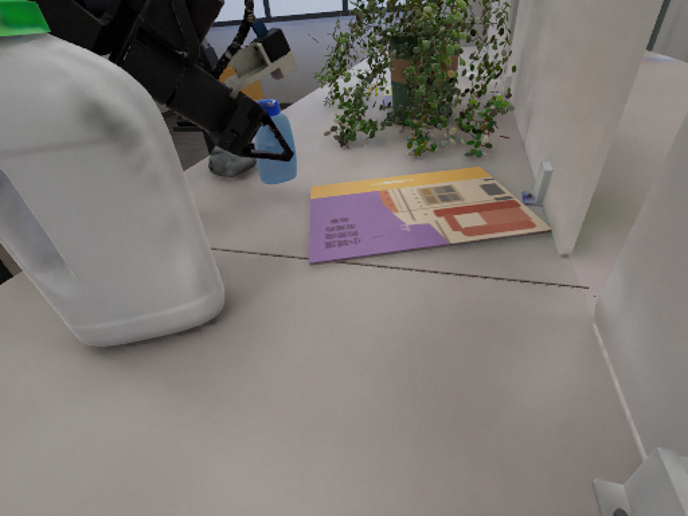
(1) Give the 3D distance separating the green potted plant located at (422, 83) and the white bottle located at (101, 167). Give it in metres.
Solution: 0.484 meters
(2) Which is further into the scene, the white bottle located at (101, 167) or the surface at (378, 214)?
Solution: The surface at (378, 214)
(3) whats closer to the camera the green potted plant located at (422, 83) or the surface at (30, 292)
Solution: The surface at (30, 292)
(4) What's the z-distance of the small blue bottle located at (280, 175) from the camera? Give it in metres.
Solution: 0.481 meters
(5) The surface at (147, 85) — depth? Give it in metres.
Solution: 0.355 meters
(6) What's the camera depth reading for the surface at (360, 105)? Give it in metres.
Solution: 0.669 meters
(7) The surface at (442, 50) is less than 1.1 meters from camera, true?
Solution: Yes
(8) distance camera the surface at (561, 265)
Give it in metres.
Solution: 0.337 meters
